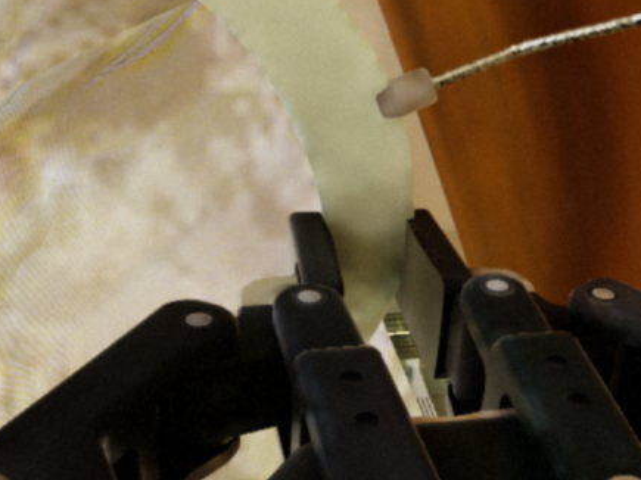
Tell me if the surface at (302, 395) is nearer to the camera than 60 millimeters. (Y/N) N
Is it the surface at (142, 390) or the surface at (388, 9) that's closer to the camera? the surface at (142, 390)
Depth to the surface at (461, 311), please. 131 millimeters
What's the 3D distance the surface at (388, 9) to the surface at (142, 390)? 176 millimeters
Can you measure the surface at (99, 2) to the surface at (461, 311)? 763 millimeters
